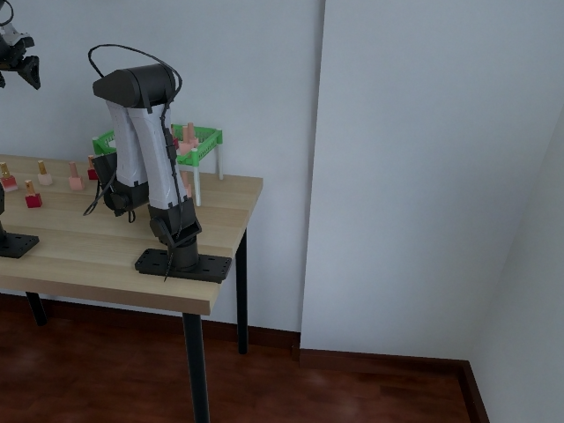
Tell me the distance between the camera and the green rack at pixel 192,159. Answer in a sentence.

The green rack at pixel 192,159 has a depth from the camera of 1.06 metres.

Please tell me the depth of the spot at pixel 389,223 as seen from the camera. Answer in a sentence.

Seen from the camera, the spot at pixel 389,223 lies at a depth of 1.26 metres.

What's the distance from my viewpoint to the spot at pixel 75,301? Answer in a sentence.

Relative to the camera, the spot at pixel 75,301 sits at a depth of 1.72 metres.

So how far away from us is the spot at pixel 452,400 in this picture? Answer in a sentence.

In this image, the depth of the spot at pixel 452,400 is roughly 1.46 metres.

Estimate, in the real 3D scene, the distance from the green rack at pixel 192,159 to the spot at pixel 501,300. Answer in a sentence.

Taking depth into account, the green rack at pixel 192,159 and the spot at pixel 501,300 are 1.06 metres apart.

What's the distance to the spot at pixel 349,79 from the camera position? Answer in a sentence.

In camera coordinates, the spot at pixel 349,79 has a depth of 1.06 metres.

